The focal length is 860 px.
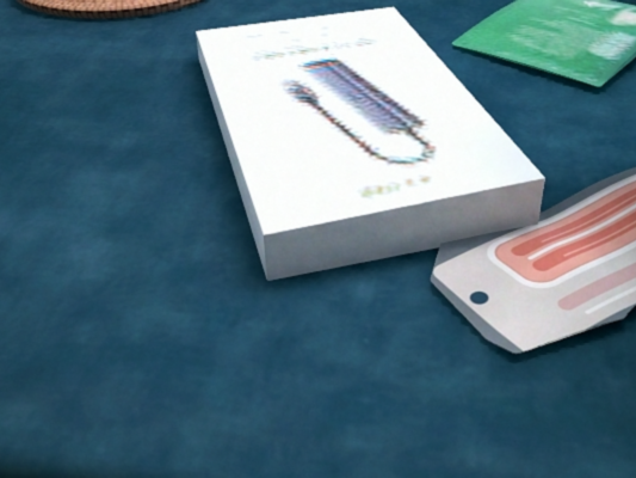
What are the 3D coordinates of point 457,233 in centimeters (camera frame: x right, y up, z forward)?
(5.3, 0.2, 32.9)

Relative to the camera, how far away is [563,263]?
0.31 meters

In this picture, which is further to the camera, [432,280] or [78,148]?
[78,148]

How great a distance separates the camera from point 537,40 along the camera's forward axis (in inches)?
18.23

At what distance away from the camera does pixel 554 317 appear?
0.29 metres

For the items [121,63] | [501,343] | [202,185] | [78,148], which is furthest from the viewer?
[121,63]

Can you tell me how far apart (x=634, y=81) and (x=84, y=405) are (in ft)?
1.03

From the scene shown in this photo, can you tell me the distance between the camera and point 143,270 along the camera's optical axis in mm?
326

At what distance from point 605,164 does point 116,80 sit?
24.8 cm

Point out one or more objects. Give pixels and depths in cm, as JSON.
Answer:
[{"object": "white box", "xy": [351, 90], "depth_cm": 39.4}, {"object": "green sachet", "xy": [617, 32], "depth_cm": 46.3}]

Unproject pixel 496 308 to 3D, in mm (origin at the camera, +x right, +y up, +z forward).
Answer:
(62, -24, 299)

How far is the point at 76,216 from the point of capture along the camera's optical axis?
1.166ft

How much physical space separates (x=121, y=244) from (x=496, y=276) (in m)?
0.14

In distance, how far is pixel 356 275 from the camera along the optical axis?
0.32 metres

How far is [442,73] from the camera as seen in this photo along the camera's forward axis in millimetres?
403

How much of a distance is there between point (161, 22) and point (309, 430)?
0.32 m

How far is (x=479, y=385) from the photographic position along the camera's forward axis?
27.5cm
